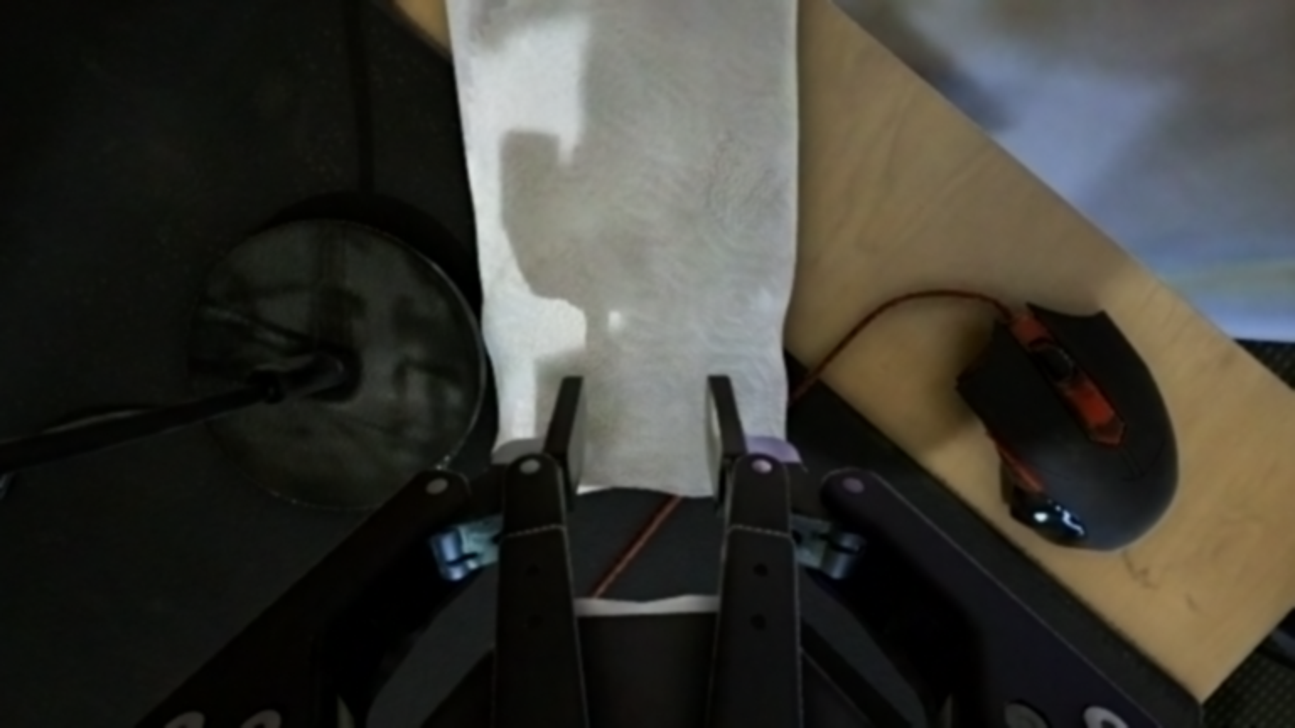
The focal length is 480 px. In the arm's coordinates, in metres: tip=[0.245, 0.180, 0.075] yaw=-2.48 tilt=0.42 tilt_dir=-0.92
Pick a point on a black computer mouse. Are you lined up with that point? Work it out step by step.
Black computer mouse: at (1086, 430)
Spot straight below the gripper: (646, 387)
Offset right in the picture: about 0.178 m
Offset up in the picture: about -0.019 m
Picture right, in the arm's axes = (cos(yaw), sin(yaw)) = (cos(-2.48), sin(-2.48)) = (-0.789, -0.614)
Picture up, in the arm's axes = (-sin(yaw), cos(yaw)) = (0.614, -0.789)
Move = offset right * picture right + offset up * picture up = 0.178 * (-0.789, -0.614) + (-0.019) * (0.614, -0.789) = (-0.152, -0.094) m
New position = tip + move = (0.245, 0.180) + (-0.152, -0.094) = (0.093, 0.086) m
Length of the move = sqrt((-0.152)^2 + (-0.094)^2) = 0.179 m
Lined up (within 0.02 m)? 0.179 >= 0.02, so no
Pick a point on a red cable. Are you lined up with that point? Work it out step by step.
Red cable: at (978, 295)
Spot straight below the gripper: (646, 387)
Offset right in the picture: about 0.144 m
Offset up in the picture: about 0.035 m
Picture right, in the arm's axes = (cos(yaw), sin(yaw)) = (cos(-2.48), sin(-2.48)) = (-0.789, -0.614)
Picture up, in the arm's axes = (-sin(yaw), cos(yaw)) = (0.614, -0.789)
Move = offset right * picture right + offset up * picture up = 0.144 * (-0.789, -0.614) + 0.035 * (0.614, -0.789) = (-0.092, -0.116) m
New position = tip + move = (0.245, 0.180) + (-0.092, -0.116) = (0.153, 0.064) m
Length of the move = sqrt((-0.092)^2 + (-0.116)^2) = 0.148 m
Lined up (within 0.02 m)? 0.148 >= 0.02, so no
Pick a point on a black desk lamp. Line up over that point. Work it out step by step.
Black desk lamp: at (299, 346)
Spot straight below the gripper: (646, 387)
Offset right in the picture: about -0.142 m
Offset up in the picture: about 0.013 m
Picture right, in the arm's axes = (cos(yaw), sin(yaw)) = (cos(-2.48), sin(-2.48)) = (-0.789, -0.614)
Picture up, in the arm's axes = (-sin(yaw), cos(yaw)) = (0.614, -0.789)
Move = offset right * picture right + offset up * picture up = -0.142 * (-0.789, -0.614) + 0.013 * (0.614, -0.789) = (0.120, 0.077) m
New position = tip + move = (0.245, 0.180) + (0.120, 0.077) = (0.365, 0.257) m
Length of the move = sqrt(0.120^2 + 0.077^2) = 0.143 m
Lined up before the move (within 0.02 m)? 0.143 >= 0.02, so no
